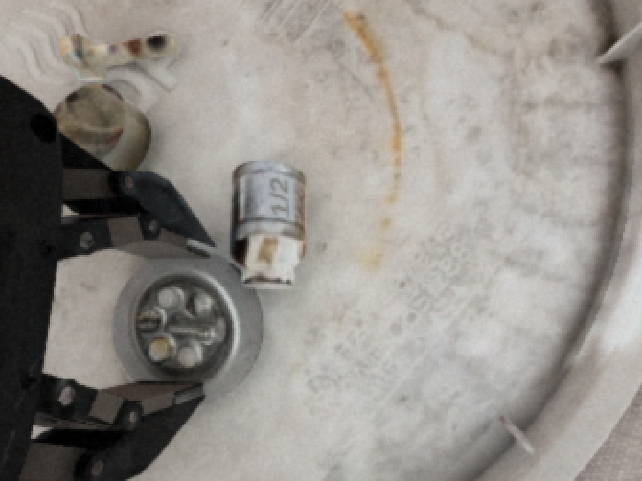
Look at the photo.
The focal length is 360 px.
the silver metal cylinder at (255, 246) span across (cm)	2.8
the drain strainer at (179, 299) span across (cm)	6.5
the silver metal cylinder at (255, 246) real-world length (cm)	4.9
the drain strainer at (179, 299) depth value (cm)	15.8
